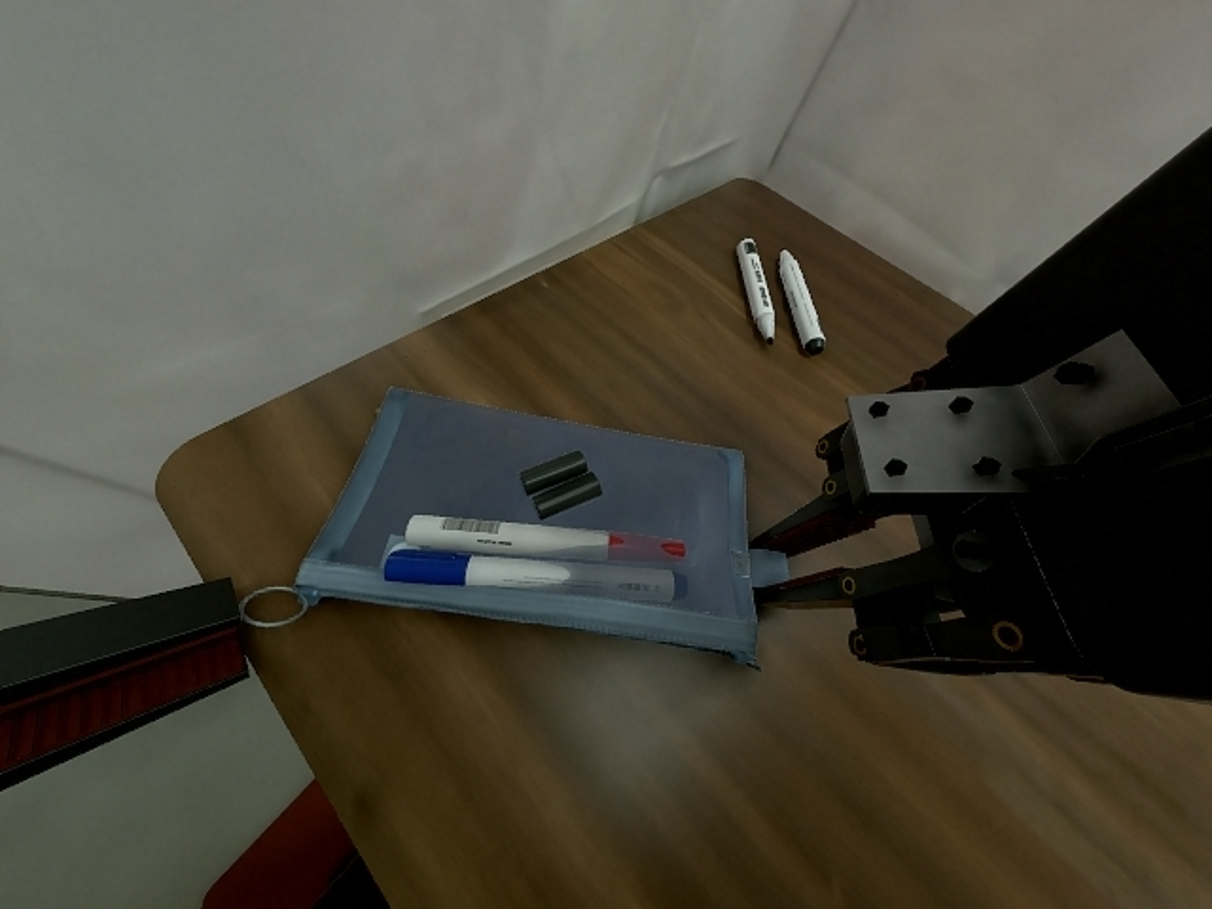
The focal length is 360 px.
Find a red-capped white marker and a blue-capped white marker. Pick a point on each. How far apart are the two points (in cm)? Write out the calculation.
Red-capped white marker: pixel (447, 536), depth ≈ 18.1 cm
Blue-capped white marker: pixel (474, 572), depth ≈ 17.4 cm
Offset across the image ≈ 2.2 cm
Depth offset = 18.1 − 17.4 = 0.7 cm
Straight-line distance = √(offset across the image² + depth offset²) = √(2.2² + 0.7²) = 2.3 cm
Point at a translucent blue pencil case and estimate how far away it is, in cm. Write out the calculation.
Location: (434, 440)
Opposite edges: (511, 620), (530, 414)
Span in the image = √((530 − 511)² + (620 − 414)²) = 207 px
True span ≈ 11.8 cm
Depth = focal length × true span ÷ span in the image = 360 × 11.8 ÷ 207 = 20.5 cm
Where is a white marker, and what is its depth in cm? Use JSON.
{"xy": [813, 341], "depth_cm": 29.8}
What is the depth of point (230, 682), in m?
0.142
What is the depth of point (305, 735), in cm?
15.6
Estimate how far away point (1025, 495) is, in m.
0.073
